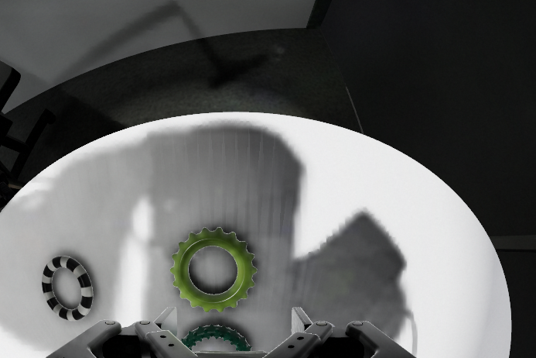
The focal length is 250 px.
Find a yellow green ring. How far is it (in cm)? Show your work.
Location: (246, 273)
Edge pixels: (170, 269), (256, 269)
Size in the image = 256 - 170 = 86 px
Actual size ≈ 6.5 cm
Depth = focal length * actual size / size in the image = 250 * 6.5 / 86 = 18.9 cm
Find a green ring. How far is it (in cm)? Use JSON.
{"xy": [209, 333], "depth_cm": 17.6}
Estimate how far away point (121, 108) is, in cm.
132.4
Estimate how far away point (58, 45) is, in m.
1.009
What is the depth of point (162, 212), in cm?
19.5
